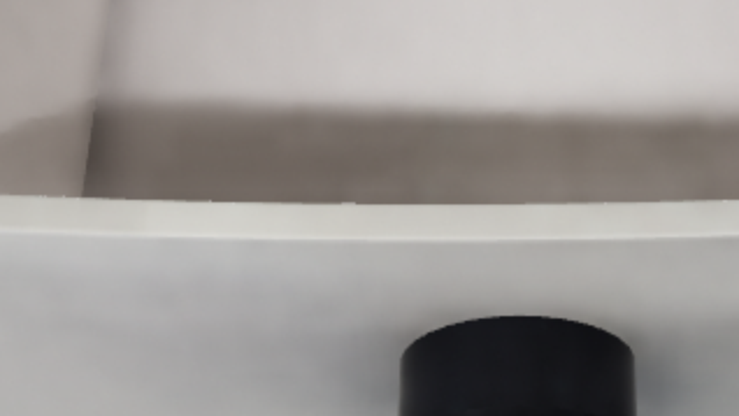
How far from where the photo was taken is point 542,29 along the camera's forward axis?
0.278 m

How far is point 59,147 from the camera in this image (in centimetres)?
25.5

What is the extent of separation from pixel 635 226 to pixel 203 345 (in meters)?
0.052

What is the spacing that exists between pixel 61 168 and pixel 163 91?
0.091ft

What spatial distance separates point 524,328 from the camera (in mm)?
168

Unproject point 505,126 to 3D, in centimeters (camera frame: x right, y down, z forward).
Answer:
(2.3, -1.4, 26.8)

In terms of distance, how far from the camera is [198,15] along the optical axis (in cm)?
28.5

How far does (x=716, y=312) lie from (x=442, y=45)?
0.120 m

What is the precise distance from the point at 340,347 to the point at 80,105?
0.105 meters

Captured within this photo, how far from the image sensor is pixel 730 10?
0.908 ft

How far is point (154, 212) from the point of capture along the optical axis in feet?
0.522

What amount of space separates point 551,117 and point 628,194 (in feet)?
0.063

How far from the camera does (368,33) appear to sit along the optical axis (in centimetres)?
28.0

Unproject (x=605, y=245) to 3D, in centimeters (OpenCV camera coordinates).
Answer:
(2.3, 0.4, 15.5)

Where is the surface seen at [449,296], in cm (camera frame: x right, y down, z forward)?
(0.8, 0.9, 16.5)

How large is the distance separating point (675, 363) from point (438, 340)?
1.11 inches

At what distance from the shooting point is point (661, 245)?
155 millimetres

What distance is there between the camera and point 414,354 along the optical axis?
6.85 inches
